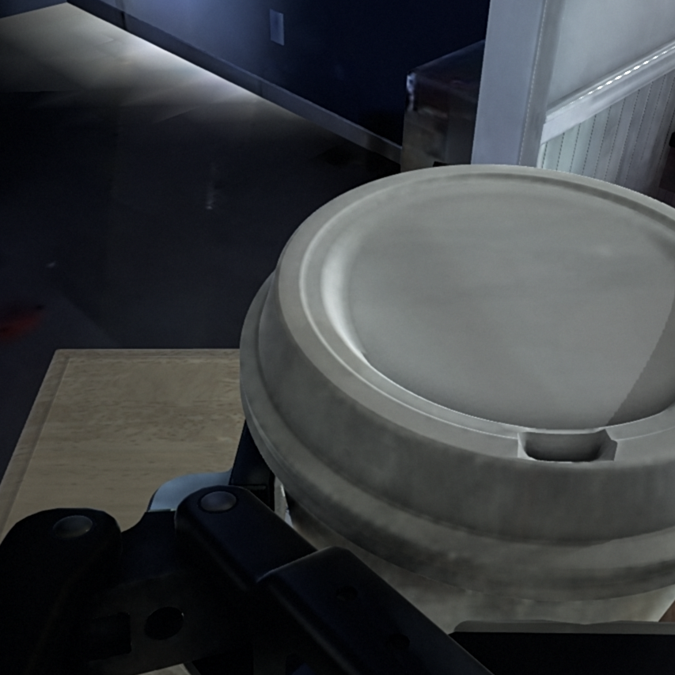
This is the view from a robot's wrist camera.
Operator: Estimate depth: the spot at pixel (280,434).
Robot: around 0.115 m
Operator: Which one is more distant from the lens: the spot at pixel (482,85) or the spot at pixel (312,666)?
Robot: the spot at pixel (482,85)
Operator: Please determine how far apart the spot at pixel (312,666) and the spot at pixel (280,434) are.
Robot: around 0.037 m
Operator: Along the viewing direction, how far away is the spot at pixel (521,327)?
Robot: around 0.124 m
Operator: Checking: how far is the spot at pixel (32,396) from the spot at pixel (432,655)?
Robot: around 1.969 m
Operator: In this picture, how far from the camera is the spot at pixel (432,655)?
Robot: around 0.079 m
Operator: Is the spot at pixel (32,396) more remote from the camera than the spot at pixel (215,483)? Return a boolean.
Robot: true
